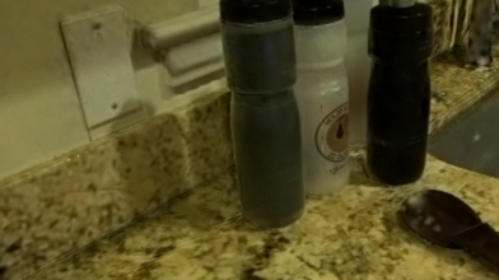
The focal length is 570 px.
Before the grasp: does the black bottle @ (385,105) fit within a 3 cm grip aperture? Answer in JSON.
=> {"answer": false}
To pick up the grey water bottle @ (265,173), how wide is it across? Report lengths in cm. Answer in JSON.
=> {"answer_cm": 6.8}
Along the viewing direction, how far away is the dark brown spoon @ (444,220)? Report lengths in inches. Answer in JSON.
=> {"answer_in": 23.6}
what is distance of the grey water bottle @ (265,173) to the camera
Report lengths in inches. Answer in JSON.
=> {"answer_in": 22.9}
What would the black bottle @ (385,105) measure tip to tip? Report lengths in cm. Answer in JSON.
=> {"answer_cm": 17.7}
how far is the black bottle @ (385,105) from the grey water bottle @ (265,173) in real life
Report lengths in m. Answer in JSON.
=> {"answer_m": 0.159}
